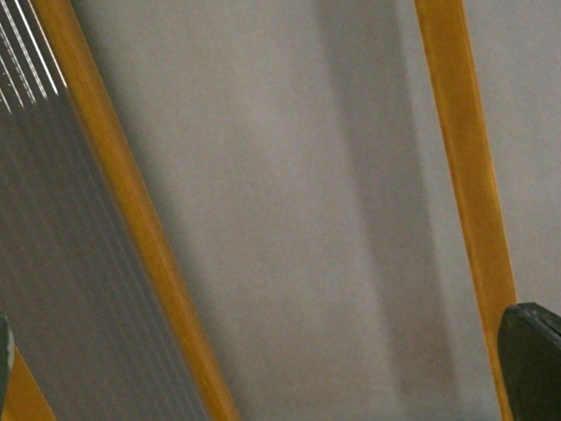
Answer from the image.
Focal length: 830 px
How far from the spot at (507, 212) is the spot at (430, 239), in inches?
1.4 inches.
Less than 6 inches from the camera: is that where the spot at (193, 14) is?
No.
Give an estimate of the distance between the spot at (193, 14) and the spot at (226, 230). Use inches.
3.9 inches.
Distance of the spot at (150, 178) from camera < 24 inches?
Yes.
Estimate how far the spot at (212, 381) lies from the spot at (178, 184) in the physical scene. Use inches.
3.6 inches.
